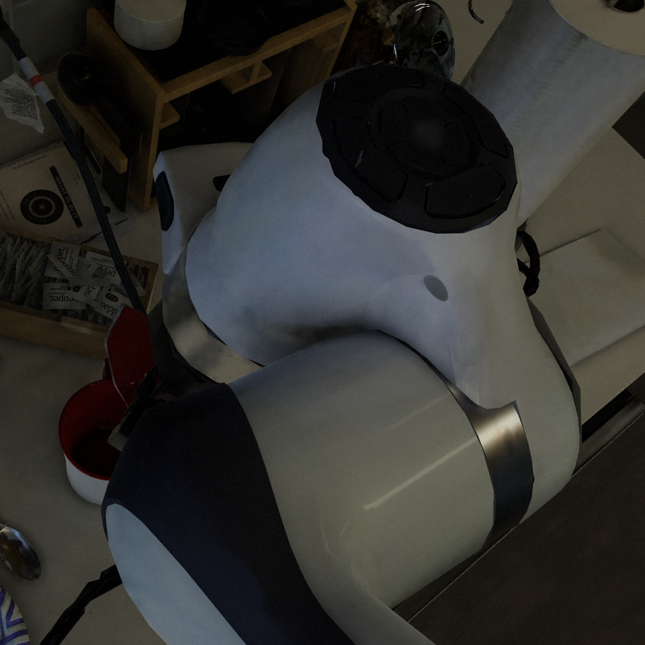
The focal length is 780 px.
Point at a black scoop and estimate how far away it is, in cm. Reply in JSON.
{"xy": [72, 84], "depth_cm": 76.1}
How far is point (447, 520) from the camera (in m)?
0.250
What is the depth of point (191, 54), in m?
0.744
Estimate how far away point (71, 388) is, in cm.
78.3
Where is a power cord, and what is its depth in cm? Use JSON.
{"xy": [16, 51], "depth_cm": 64.9}
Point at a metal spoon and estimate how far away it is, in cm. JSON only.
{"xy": [19, 553], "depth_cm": 70.4}
